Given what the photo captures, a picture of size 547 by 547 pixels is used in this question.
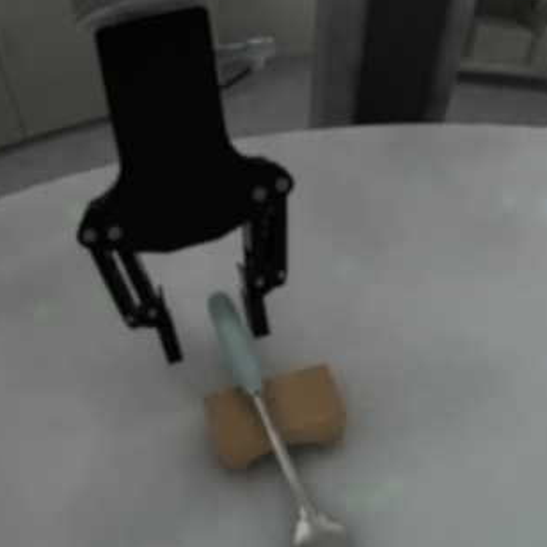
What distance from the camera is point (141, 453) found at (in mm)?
229

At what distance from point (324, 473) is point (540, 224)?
9.91 inches

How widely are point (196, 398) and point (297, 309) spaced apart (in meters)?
0.08

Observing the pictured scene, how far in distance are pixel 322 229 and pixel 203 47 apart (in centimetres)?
17.1

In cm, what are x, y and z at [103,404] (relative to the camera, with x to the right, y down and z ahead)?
(-9.1, 6.4, 24.9)

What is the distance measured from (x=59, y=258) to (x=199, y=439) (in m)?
0.17

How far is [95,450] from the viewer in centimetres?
23.1

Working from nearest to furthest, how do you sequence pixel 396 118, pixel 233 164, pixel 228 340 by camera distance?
pixel 233 164 < pixel 228 340 < pixel 396 118

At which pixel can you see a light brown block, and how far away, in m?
(320, 414), 0.209 m

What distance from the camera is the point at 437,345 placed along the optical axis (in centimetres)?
26.5

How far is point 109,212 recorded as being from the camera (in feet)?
0.64

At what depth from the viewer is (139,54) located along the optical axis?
0.18m

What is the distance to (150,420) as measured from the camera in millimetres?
241

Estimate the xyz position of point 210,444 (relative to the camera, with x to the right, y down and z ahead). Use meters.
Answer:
(-0.032, 0.081, 0.231)

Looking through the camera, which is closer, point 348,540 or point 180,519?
point 348,540

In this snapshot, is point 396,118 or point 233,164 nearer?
point 233,164

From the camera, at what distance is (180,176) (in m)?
0.20

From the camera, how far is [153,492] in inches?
8.46
